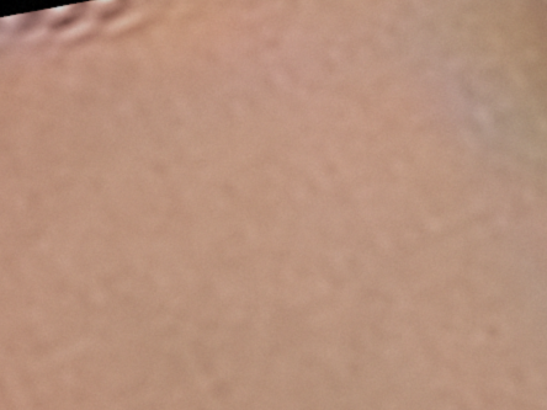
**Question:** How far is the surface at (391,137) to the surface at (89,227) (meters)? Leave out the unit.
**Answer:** 0.05

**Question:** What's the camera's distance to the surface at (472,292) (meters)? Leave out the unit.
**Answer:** 0.56

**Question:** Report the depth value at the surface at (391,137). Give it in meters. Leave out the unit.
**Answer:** 0.57

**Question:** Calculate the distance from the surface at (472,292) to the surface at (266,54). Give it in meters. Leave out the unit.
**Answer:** 0.05

